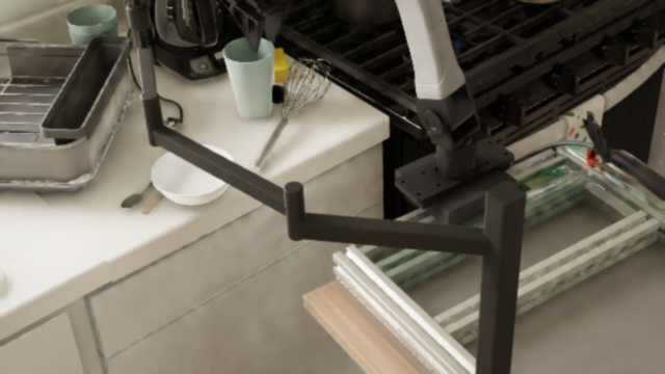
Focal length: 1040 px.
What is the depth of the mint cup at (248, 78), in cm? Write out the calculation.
Physical size ≈ 7.4 cm
Endpoints: (230, 78), (273, 78)
Apparent size = 273 - 230 = 43 px
Depth = focal length · physical size / apparent size = 1040 · 7.4 / 43 = 179.0 cm
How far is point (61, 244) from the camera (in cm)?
159.4
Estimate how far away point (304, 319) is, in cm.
195.3
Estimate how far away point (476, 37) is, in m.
2.10
